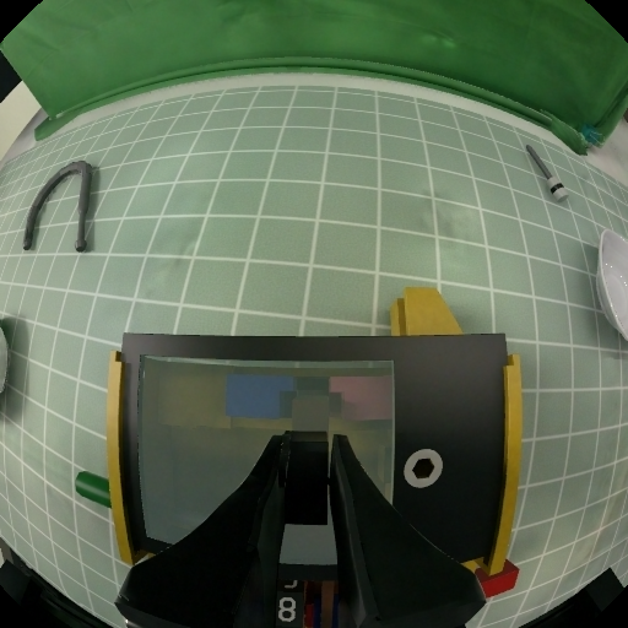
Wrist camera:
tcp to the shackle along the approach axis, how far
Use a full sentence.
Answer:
The remaining forward travel before the fingers are even with the shackle is 0.185 m.
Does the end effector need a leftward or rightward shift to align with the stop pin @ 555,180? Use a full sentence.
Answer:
Horizontally, the stop pin @ 555,180 is offset from the gripper to the right.
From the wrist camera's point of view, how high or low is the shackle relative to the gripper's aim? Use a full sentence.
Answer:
In end-effector coordinates, the vertical delta from the gripper's pointing axis to the shackle is 0.157 m up.
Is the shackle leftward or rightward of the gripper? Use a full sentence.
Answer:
Relative to my fingers, the shackle is on my left.
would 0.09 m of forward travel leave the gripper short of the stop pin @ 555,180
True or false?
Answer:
True
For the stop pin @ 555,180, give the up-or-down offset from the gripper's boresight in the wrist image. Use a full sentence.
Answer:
In the gripper frame, the vertical correction needed to align with the stop pin @ 555,180 is 0.159 m up.
